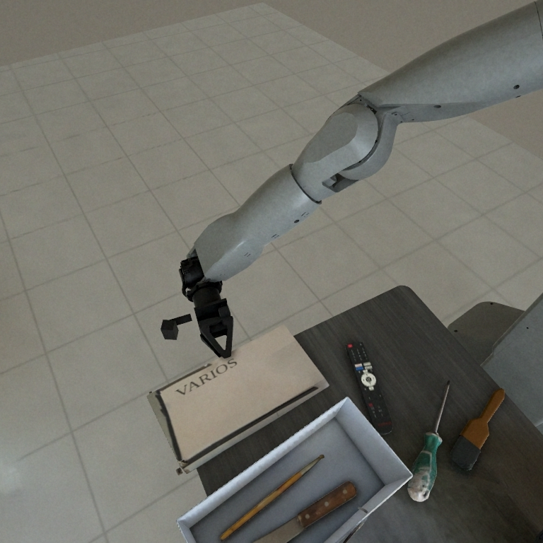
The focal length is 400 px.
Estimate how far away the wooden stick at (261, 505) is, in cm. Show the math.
True span ≈ 19.9 cm
Endpoints: (220, 539), (323, 455)
Apparent span = sqrt((323 - 220)^2 + (539 - 455)^2) = 133 px
Distance from the camera = focal length * true span / apparent span = 400 * 19.9 / 133 = 59.8 cm
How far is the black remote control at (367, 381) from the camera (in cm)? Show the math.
True span ≈ 17.7 cm
Endpoints: (354, 342), (385, 434)
Apparent span = sqrt((385 - 354)^2 + (434 - 342)^2) = 97 px
Distance from the camera = focal length * true span / apparent span = 400 * 17.7 / 97 = 73.0 cm
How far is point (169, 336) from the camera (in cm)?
80.6
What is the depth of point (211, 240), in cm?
81.8
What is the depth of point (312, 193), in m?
0.721
